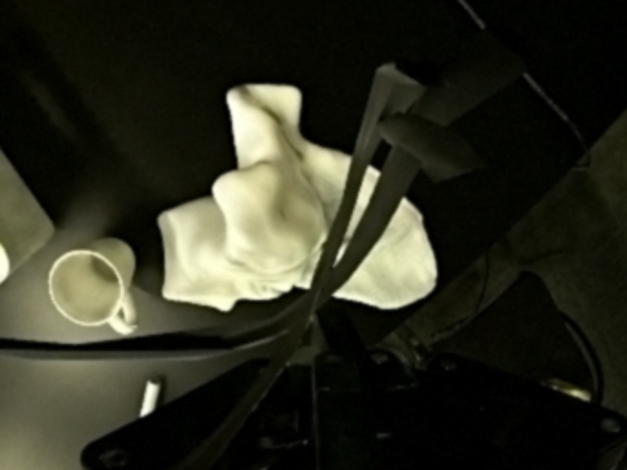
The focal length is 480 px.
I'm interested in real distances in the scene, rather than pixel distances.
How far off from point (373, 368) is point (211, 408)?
4.4 cm

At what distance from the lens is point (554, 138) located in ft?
1.945

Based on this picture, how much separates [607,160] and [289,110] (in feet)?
4.539

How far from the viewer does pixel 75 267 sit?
1.622 ft

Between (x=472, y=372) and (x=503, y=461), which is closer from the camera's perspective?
(x=503, y=461)

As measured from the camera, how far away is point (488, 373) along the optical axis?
0.387ft

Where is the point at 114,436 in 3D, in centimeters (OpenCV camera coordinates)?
(-3.9, 4.0, 8.3)

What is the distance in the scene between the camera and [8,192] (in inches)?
17.33

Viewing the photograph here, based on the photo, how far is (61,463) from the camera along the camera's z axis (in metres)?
0.596

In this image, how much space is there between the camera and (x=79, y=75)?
49.2cm

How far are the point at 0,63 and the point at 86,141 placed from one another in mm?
158

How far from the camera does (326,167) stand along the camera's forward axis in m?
0.534

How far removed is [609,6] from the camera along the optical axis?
0.566m

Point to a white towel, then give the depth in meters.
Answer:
[293, 198], 0.495 meters

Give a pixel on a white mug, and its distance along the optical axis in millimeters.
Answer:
[88, 291], 503 millimeters

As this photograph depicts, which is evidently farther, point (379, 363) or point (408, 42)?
point (408, 42)

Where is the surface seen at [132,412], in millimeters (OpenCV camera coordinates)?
(-243, 245, 592)

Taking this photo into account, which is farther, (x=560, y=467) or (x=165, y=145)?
(x=165, y=145)

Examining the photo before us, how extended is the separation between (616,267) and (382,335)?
1370 mm
